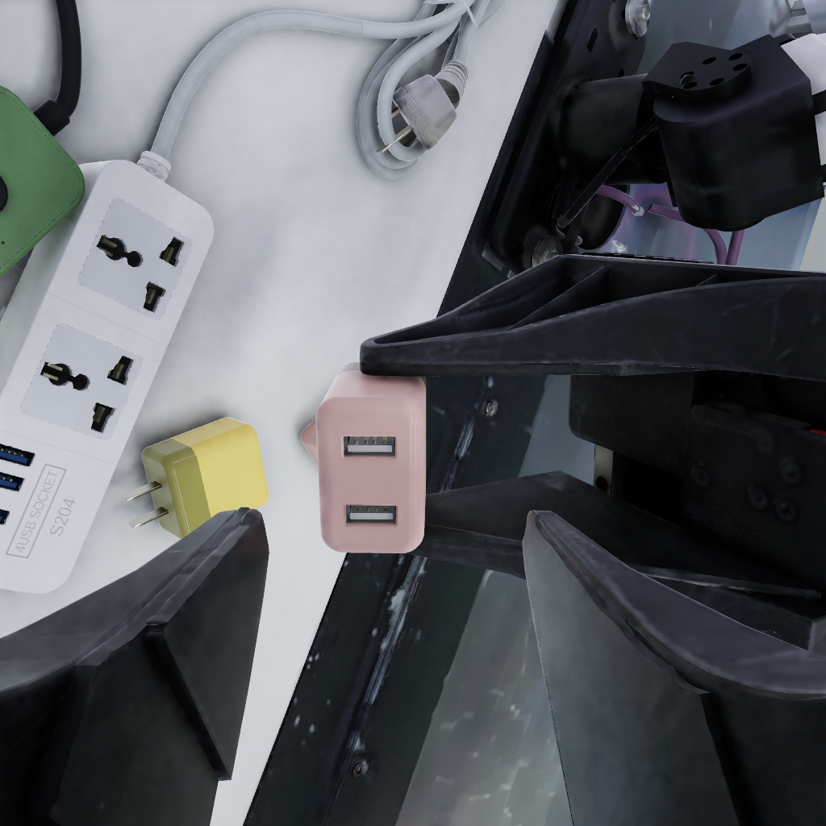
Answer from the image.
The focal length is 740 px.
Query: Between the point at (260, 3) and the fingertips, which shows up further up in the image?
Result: The point at (260, 3).
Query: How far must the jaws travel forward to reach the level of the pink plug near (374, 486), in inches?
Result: 1.0 in.
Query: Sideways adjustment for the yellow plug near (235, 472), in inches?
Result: 2.8 in to the left.
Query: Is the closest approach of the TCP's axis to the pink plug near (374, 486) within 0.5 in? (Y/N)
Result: N.
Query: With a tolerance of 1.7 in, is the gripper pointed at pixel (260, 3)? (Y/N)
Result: N.
